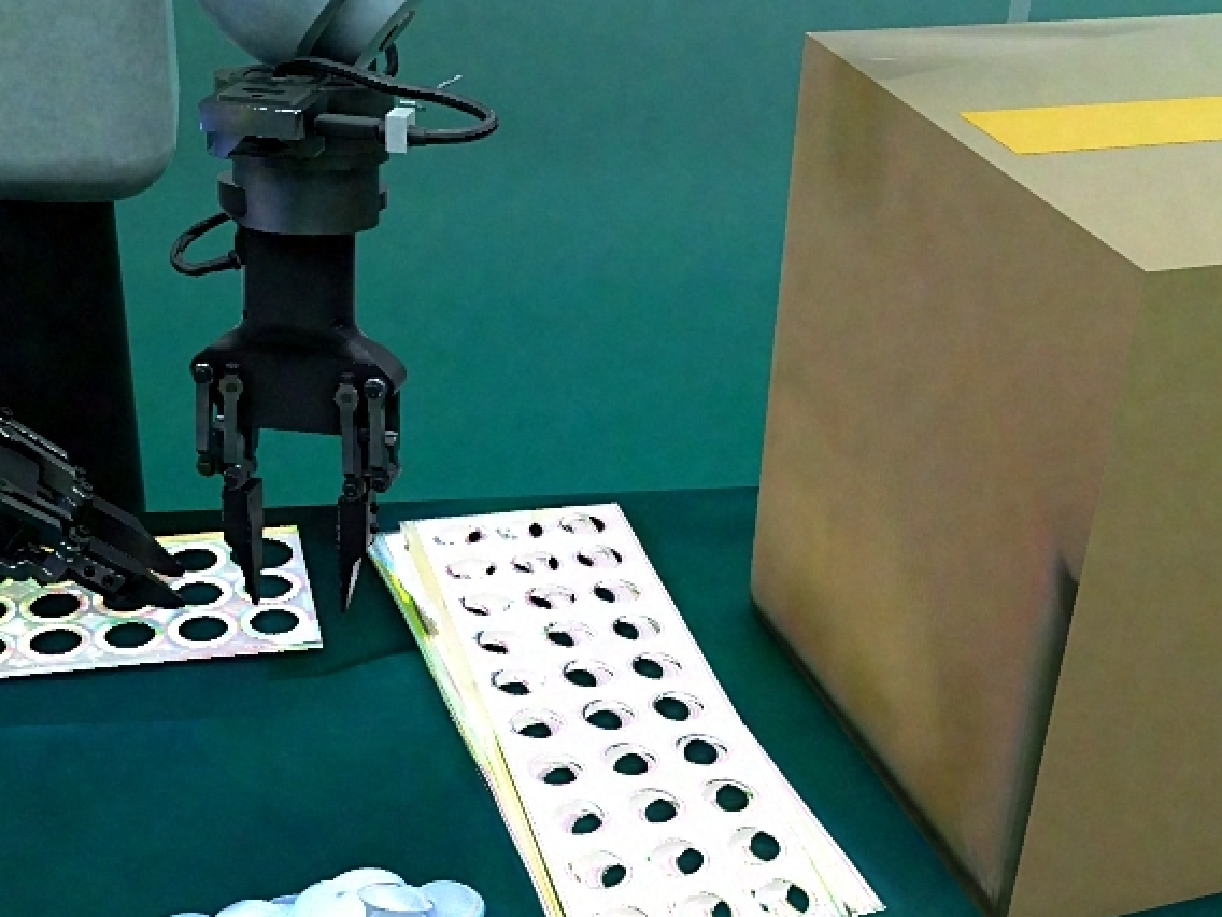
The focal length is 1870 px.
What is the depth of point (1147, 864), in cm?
79.1
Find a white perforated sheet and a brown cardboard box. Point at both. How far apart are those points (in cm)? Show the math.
White perforated sheet: pixel (769, 812), depth: about 83.4 cm
Brown cardboard box: pixel (1197, 453), depth: about 67.3 cm
Gap across the image: about 20.6 cm
Depth gap = 83.4 - 67.3 = 16.1 cm
Straight-line distance = sqrt(gap across the image^2 + depth gap^2) = sqrt(20.6^2 + 16.1^2) = 26.1 cm
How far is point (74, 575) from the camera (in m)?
0.912
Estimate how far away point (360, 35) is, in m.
0.748
